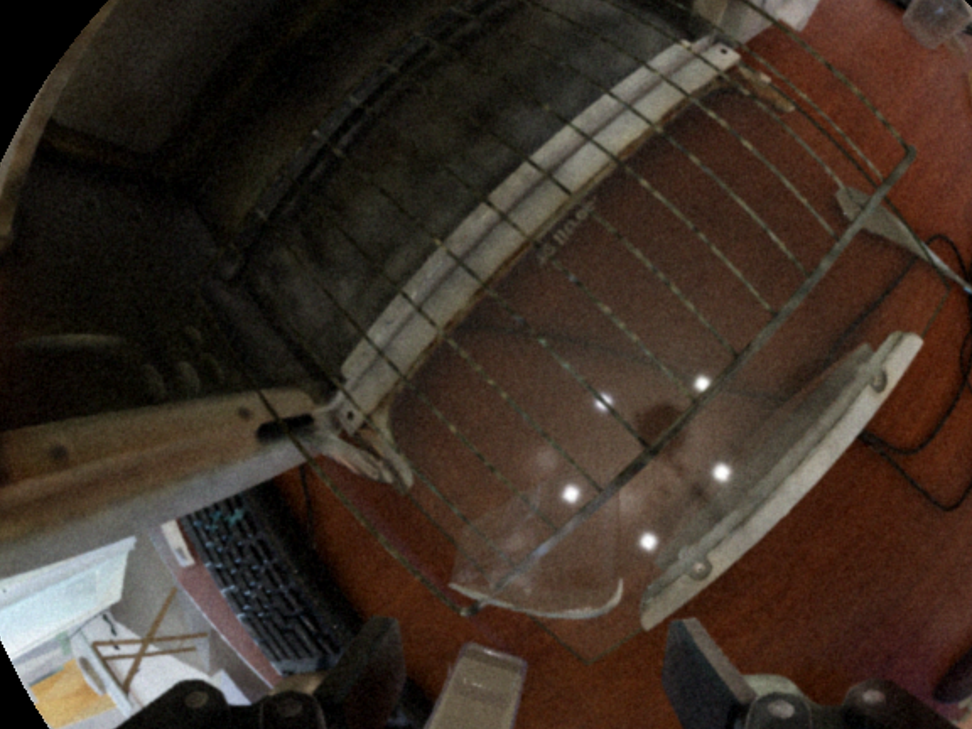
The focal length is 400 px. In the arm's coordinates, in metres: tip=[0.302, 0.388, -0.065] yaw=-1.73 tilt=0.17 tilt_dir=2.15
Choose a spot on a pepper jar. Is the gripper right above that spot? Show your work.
Pepper jar: at (469, 724)
Going straight down, the gripper lands at: (543, 606)
Offset right in the image ≈ -0.038 m
Offset up in the image ≈ -0.099 m
Image right, in the arm's axes = (cos(yaw), sin(yaw)) = (cos(-1.73), sin(-1.73)) = (-0.159, -0.987)
Image up, in the arm's axes = (-sin(yaw), cos(yaw)) = (0.987, -0.159)
Move = offset right × image right + offset up × image up = -0.038 × (-0.159, -0.987) + (-0.099) × (0.987, -0.159) = (-0.092, 0.053) m
Goal = tip + move = (0.302, 0.388) + (-0.092, 0.053) = (0.210, 0.441) m
Length of the move = √((-0.092)² + 0.053²) = 0.106 m
Lined up (within 0.02 m)? 0.106 ≥ 0.02, so no
